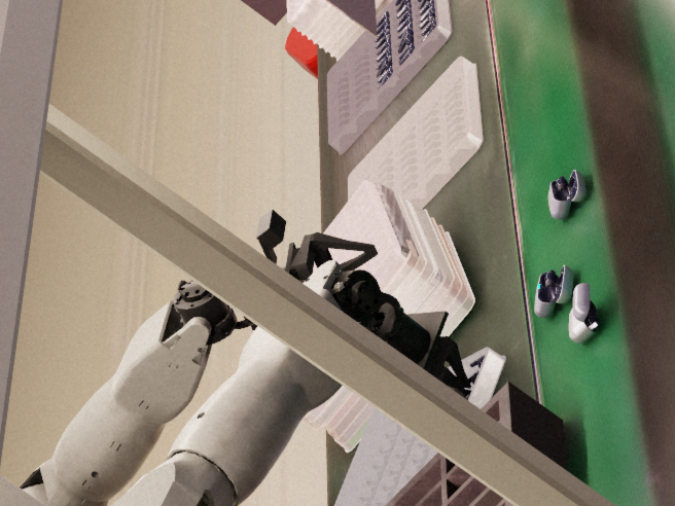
estimated depth of the spot at pixel (558, 476): 2.6 m.
the open earbud case located at (575, 190) depth (from camera): 4.3 m.
the spot at pixel (344, 41) depth estimate: 5.4 m.
d(the open earbud case located at (575, 190), the spot at pixel (186, 342)): 0.5 m.
the spot at pixel (341, 168) observed depth: 5.1 m.
